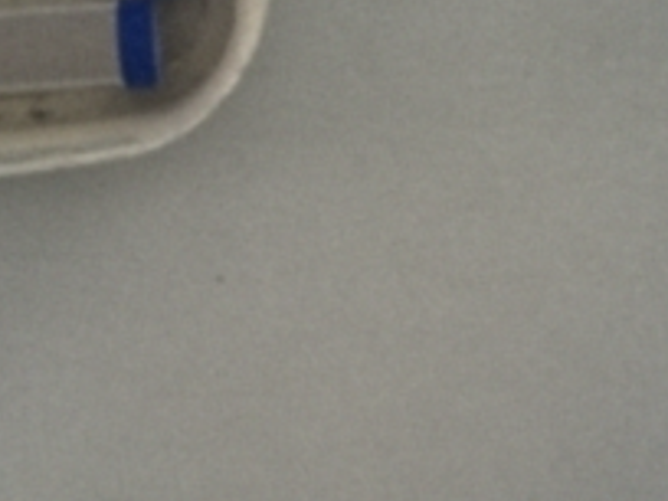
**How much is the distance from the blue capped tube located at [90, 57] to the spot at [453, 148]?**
About 146 mm.

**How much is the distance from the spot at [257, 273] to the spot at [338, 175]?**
About 50 mm.

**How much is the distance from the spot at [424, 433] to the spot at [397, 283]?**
About 61 mm.

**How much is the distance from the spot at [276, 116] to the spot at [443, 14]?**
About 77 mm.

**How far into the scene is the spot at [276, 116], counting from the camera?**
About 624 mm.

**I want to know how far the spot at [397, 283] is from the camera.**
About 631 mm.

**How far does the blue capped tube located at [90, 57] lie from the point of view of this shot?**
About 585 mm.

